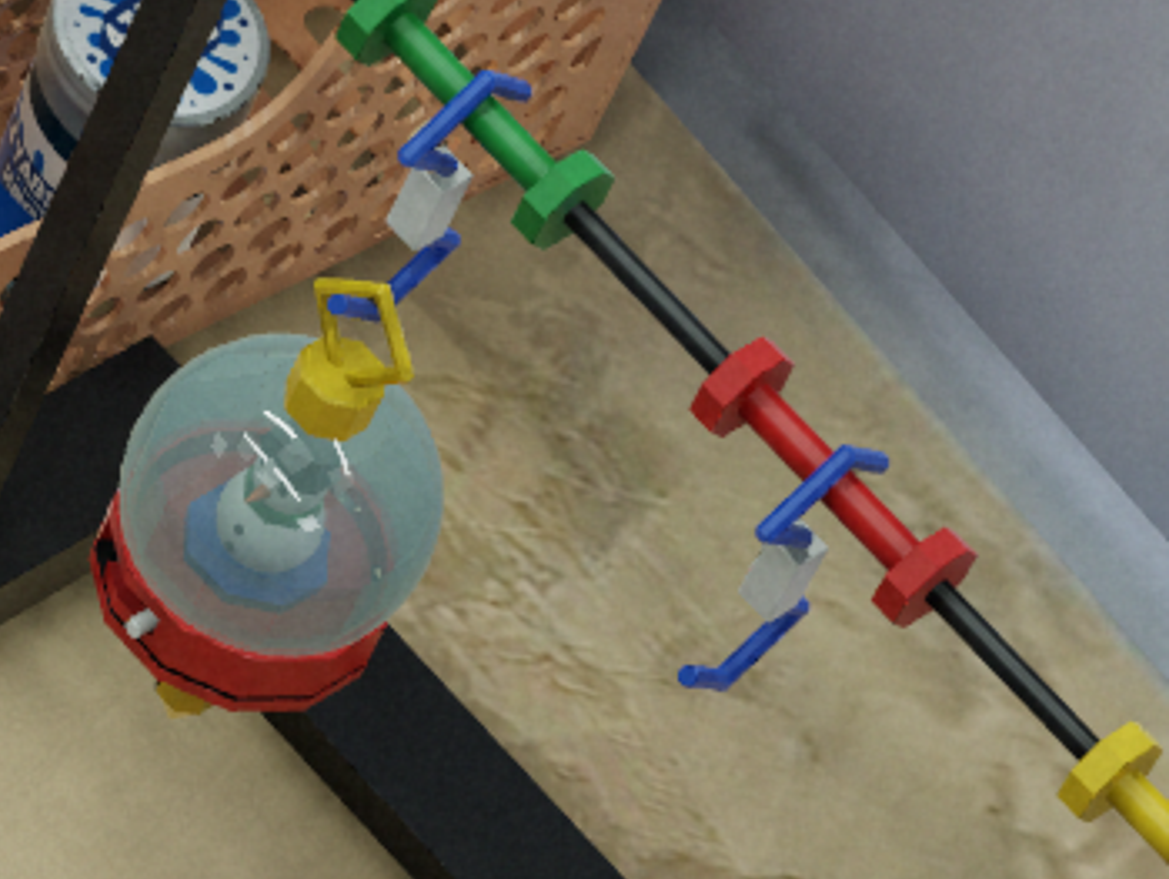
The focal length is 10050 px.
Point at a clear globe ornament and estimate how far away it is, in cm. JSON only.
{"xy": [345, 476], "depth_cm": 242.0}
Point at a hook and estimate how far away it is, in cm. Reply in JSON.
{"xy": [429, 175], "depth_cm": 235.5}
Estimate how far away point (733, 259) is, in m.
2.739
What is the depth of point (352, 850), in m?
2.579
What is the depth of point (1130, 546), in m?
2.720
